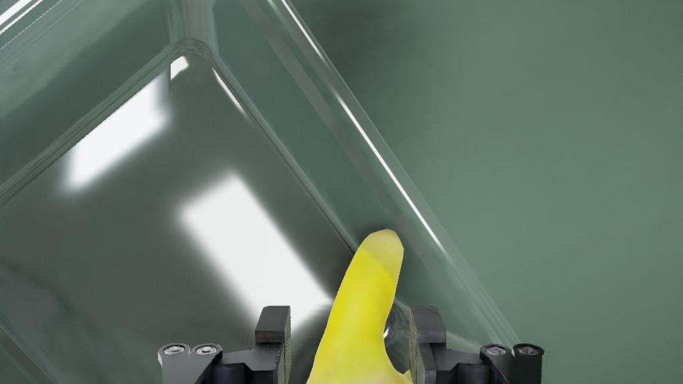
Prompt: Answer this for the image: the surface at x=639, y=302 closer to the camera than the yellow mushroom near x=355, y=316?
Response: No.

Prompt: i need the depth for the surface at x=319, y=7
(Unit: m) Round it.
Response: Close to 0.18 m.

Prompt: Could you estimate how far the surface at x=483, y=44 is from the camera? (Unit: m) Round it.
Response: That's 0.20 m.

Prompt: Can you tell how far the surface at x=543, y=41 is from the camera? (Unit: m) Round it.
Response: Roughly 0.20 m.

